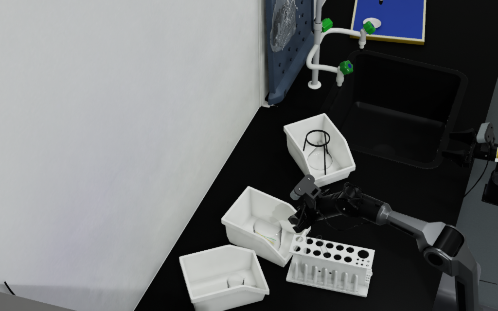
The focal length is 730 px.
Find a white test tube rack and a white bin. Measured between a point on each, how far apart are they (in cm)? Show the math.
White test tube rack: at (316, 268), depth: about 206.1 cm
White bin: at (207, 284), depth: about 211.7 cm
Difference across the image: about 31.9 cm
Depth difference = 211.7 - 206.1 = 5.6 cm
Straight-line distance = sqrt(difference across the image^2 + depth difference^2) = sqrt(31.9^2 + 5.6^2) = 32.4 cm
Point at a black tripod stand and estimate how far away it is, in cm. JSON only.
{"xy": [319, 130], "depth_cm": 239.8}
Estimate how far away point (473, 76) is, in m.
2.778
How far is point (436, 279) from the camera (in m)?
2.117
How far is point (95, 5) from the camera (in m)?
1.454
